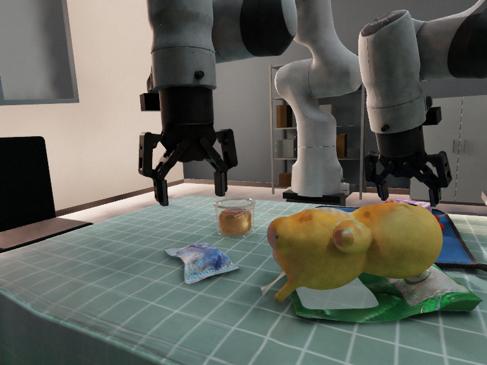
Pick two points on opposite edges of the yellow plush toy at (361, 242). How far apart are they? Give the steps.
Real size: about 19.8 cm
Opposite edges: (274, 259), (444, 227)
Size in pixels = sqrt((444 - 274)^2 + (259 - 227)^2) = 173 px
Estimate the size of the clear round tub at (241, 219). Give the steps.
Real size: about 7.4 cm
Opposite edges: (216, 223), (254, 221)
Size in pixels = sqrt((254 - 216)^2 + (223 - 221)^2) = 38 px
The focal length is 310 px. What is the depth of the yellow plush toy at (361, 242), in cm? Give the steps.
Depth = focal length * real size / size in pixels = 310 * 19.8 / 173 = 35.5 cm
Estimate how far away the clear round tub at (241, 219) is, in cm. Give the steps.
Depth = focal length * real size / size in pixels = 310 * 7.4 / 38 = 60.4 cm
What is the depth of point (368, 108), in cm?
54.0
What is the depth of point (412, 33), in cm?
46.4
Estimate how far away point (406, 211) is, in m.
0.351
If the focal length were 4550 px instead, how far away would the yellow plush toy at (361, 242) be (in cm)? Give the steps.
Depth = focal length * real size / size in pixels = 4550 * 19.8 / 173 = 520.8 cm
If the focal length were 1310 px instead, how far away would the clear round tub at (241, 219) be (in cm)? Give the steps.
Depth = focal length * real size / size in pixels = 1310 * 7.4 / 38 = 255.1 cm
